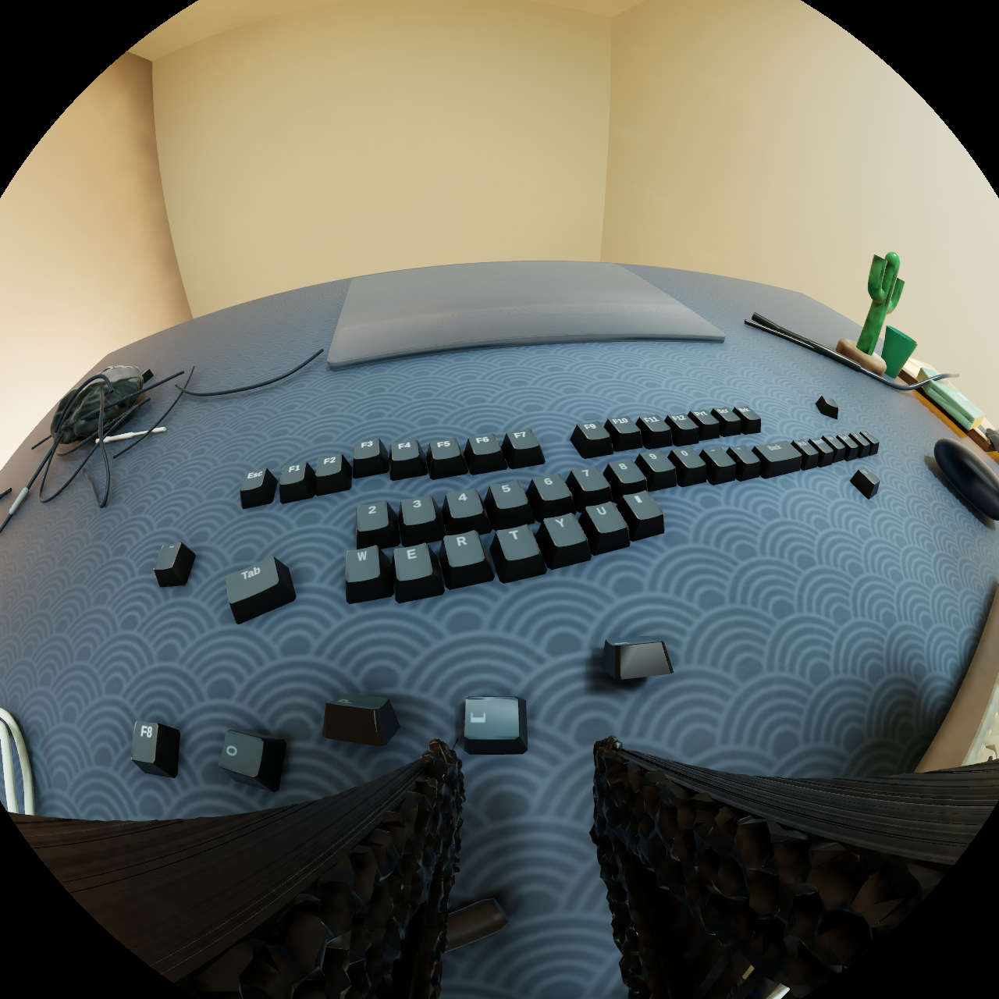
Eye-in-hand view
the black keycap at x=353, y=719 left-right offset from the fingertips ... left: 4.2 centimetres
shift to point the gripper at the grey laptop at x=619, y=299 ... right: 11.7 centimetres / up: 27.2 centimetres
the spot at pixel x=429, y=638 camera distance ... 12.5 centimetres
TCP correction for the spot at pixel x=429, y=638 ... left: 2.7 centimetres / up: 0.9 centimetres
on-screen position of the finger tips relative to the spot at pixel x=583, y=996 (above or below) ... above
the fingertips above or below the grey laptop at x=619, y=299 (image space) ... below
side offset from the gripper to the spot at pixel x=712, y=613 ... right: 7.3 centimetres
